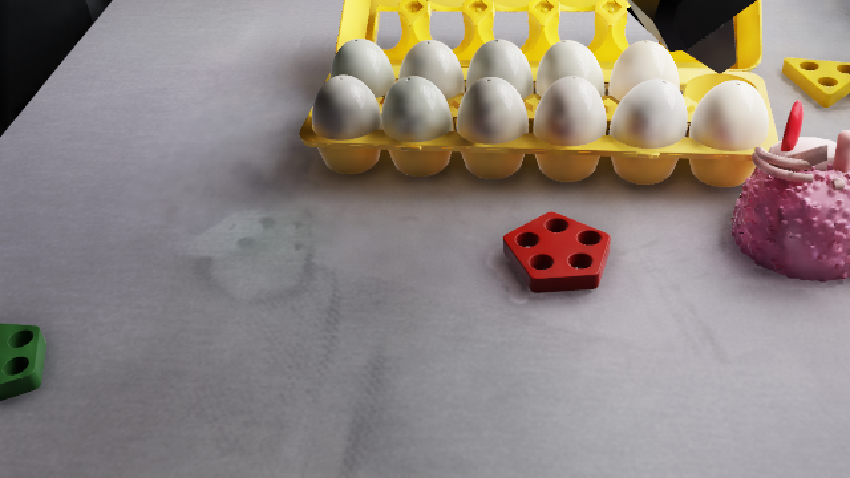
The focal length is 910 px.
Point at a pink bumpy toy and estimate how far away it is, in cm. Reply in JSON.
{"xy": [781, 226], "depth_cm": 43.7}
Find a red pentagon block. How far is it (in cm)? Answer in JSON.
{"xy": [542, 247], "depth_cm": 46.2}
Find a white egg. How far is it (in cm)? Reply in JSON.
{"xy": [360, 114], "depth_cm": 51.7}
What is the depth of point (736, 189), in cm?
50.5
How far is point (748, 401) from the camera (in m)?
0.387
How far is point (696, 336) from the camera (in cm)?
41.9
